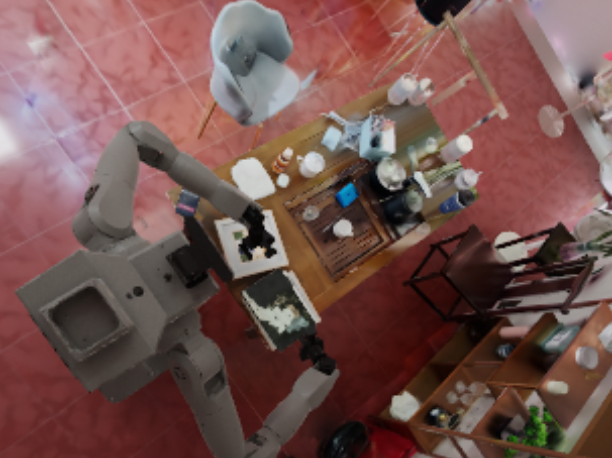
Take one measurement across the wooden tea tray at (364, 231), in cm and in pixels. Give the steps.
Real size ≈ 35.8 cm
Edges: (323, 199), (362, 262)
Apparent size = √((362 − 323)² + (262 − 199)²) = 74 px
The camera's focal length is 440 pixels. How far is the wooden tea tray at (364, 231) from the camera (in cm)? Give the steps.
Distance from the camera = focal length × real size / apparent size = 440 × 35.8 / 74 = 212.9 cm
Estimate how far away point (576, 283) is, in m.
2.264
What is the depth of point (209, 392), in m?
1.185
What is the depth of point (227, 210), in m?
1.509
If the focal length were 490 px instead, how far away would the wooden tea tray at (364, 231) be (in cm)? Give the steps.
Distance from the camera = focal length × real size / apparent size = 490 × 35.8 / 74 = 237.1 cm
